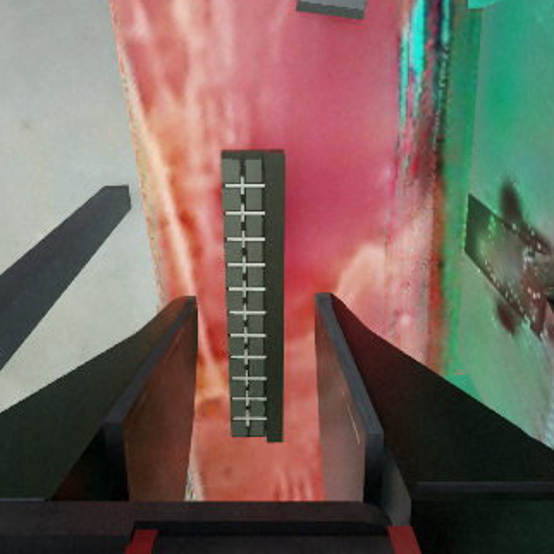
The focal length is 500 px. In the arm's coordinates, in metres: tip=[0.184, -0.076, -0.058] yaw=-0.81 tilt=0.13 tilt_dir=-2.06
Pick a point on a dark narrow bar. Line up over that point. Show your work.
Dark narrow bar: at (255, 267)
Spot straight below the gripper: (258, 321)
Error right in the picture ≈ -0.001 m
Error up in the picture ≈ 0.018 m
Picture right, in the arm's axes = (cos(yaw), sin(yaw)) = (cos(-0.81), sin(-0.81)) = (0.689, -0.724)
Picture up, in the arm's axes = (-sin(yaw), cos(yaw)) = (0.724, 0.689)
Move = error right · picture right + error up · picture up = -0.001 · (0.689, -0.724) + 0.018 · (0.724, 0.689) = (0.012, 0.013) m
Goal = tip + move = (0.184, -0.076) + (0.012, 0.013) = (0.196, -0.063) m
Distance to move = √(0.012² + 0.013²) = 0.018 m
Lined up already (within 0.02 m)? 0.018 < 0.02, so yes
